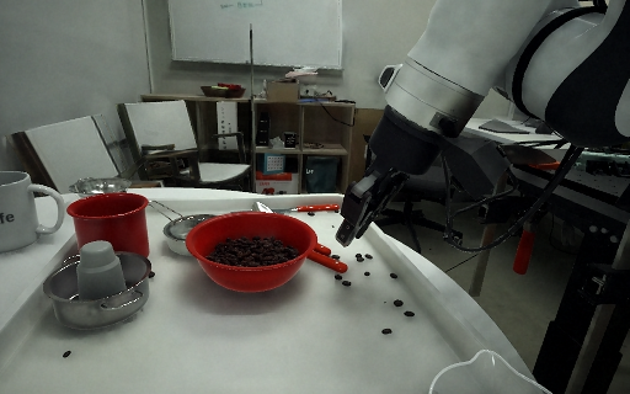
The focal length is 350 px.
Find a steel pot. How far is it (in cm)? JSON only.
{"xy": [101, 315], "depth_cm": 34.3}
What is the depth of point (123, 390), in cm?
28.7
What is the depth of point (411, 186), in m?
1.975
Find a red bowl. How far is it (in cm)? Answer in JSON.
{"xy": [206, 235], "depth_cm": 46.8}
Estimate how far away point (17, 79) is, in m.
1.169
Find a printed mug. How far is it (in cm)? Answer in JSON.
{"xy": [27, 228], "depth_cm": 49.5}
